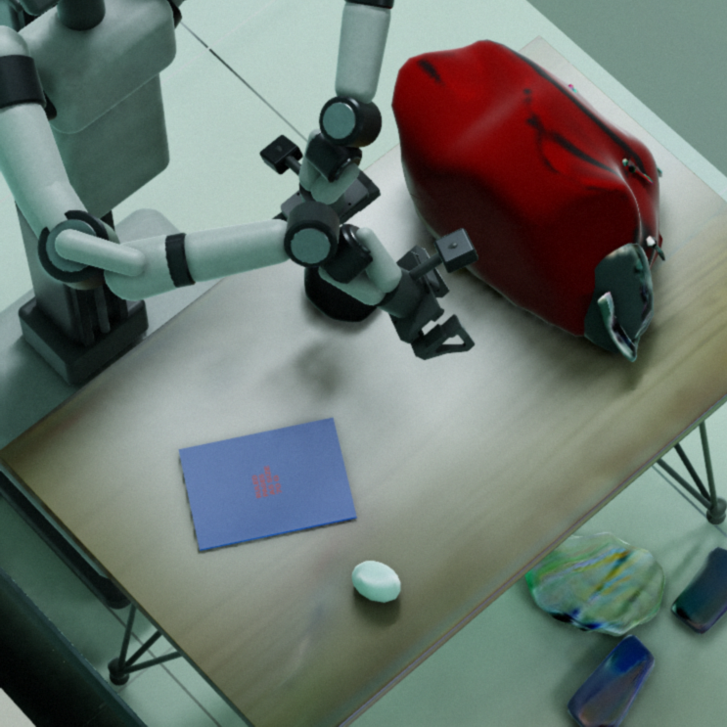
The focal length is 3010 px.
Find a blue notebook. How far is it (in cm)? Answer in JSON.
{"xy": [314, 478], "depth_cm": 398.8}
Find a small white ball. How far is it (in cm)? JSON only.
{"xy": [378, 581], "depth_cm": 387.3}
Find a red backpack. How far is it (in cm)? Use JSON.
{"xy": [513, 185], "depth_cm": 394.1}
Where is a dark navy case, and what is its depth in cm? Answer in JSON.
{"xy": [719, 584], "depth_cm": 469.6}
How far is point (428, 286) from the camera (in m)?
3.65
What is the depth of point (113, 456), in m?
4.01
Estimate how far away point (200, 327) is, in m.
4.11
